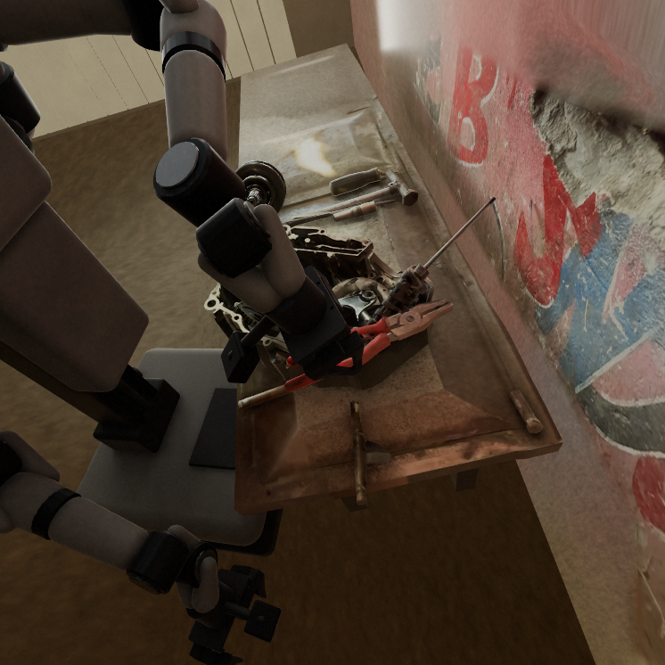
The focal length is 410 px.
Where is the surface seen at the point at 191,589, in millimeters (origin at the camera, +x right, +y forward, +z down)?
(-206, 595, 374)

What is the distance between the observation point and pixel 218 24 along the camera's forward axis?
446mm

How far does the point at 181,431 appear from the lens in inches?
38.81

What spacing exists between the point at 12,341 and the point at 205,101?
447 millimetres

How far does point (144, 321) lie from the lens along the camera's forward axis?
0.755 m

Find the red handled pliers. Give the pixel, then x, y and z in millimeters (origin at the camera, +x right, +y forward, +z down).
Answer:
(383, 327), at (64, 515, -6)

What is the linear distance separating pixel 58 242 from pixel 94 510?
0.379 metres

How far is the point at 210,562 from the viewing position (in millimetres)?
578

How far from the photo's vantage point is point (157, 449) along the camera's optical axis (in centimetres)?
96.0

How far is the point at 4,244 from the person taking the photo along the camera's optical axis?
0.493 m

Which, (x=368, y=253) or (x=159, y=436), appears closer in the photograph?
(x=368, y=253)

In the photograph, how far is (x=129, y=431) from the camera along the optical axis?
0.912 meters

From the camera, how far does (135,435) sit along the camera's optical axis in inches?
35.58

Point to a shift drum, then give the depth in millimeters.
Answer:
(410, 286), 528 millimeters

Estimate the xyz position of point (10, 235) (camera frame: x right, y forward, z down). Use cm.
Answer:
(-39.1, 49.8, -11.8)

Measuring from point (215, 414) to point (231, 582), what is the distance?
404mm

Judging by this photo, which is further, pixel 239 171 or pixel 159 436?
pixel 159 436

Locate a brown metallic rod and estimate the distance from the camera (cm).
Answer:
[368,451], 51.8 cm

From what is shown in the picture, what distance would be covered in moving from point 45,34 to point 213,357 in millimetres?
750
